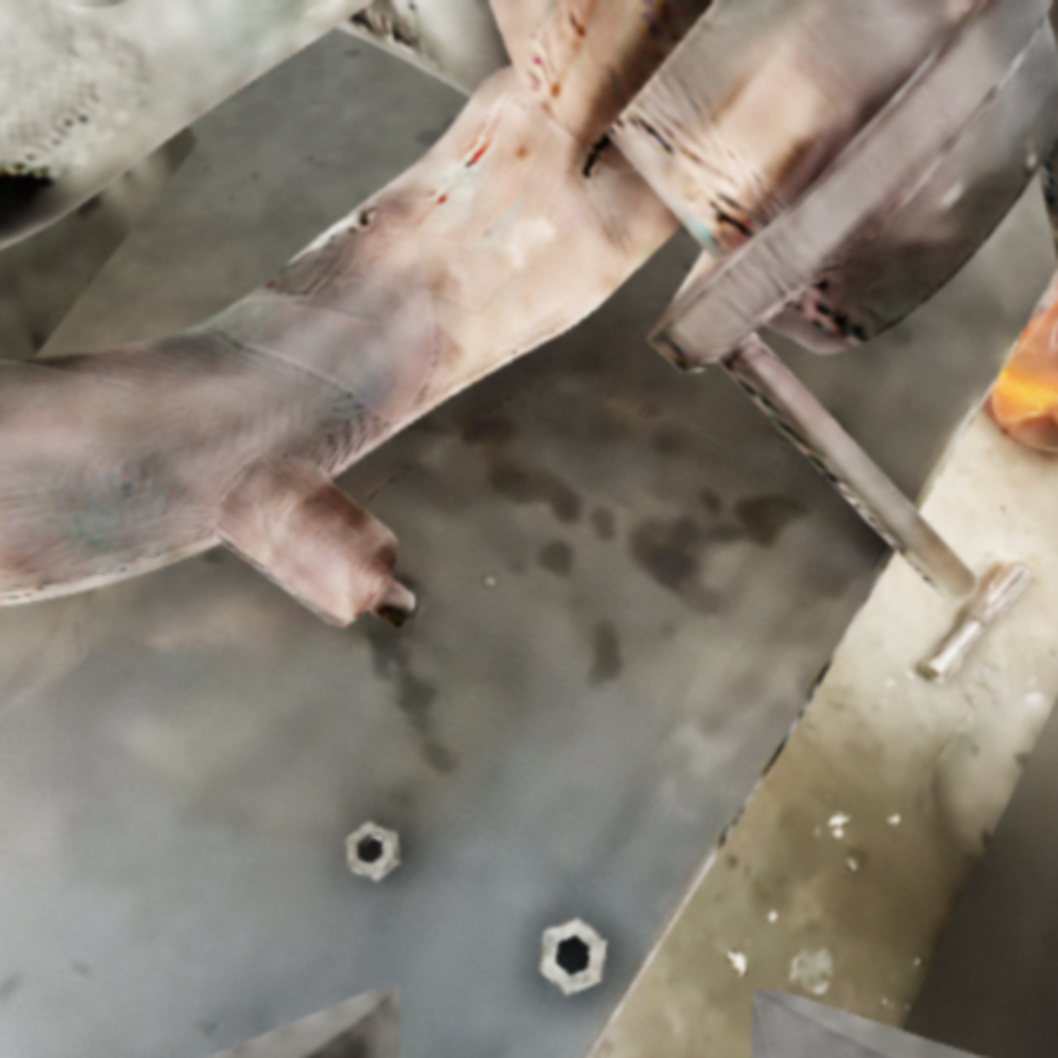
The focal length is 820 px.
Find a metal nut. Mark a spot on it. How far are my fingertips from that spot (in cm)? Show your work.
Where the fingertips would meet: at (575, 1052), depth ≈ 8.5 cm
Metal nut: at (597, 950), depth ≈ 14.4 cm
Forward = object depth - fingertip depth = 14.4 - 8.5 = 5.9 cm
Right of the fingertips ≈ 0.6 cm
Down from the fingertips ≈ 1.7 cm
Distance = √(forward² + right² + down²) = √(5.9² + 0.6² + 1.7²) = 6.2 cm
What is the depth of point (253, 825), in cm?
16.0
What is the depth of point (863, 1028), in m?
0.064
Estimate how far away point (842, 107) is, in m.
0.122
